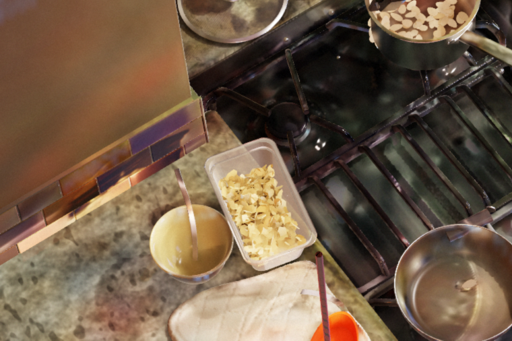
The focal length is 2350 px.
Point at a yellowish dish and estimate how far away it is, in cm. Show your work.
Location: (194, 242)
Opposite edges: (154, 260), (210, 207)
Apparent span = √((210 − 154)² + (260 − 207)²) = 77 px
True span ≈ 11.7 cm
Distance = focal length × true span / apparent span = 2350 × 11.7 / 77 = 357.1 cm
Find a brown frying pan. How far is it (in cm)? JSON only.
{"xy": [434, 277], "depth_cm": 359.2}
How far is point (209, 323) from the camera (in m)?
3.43
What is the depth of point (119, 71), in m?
3.34
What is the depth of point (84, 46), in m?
3.24
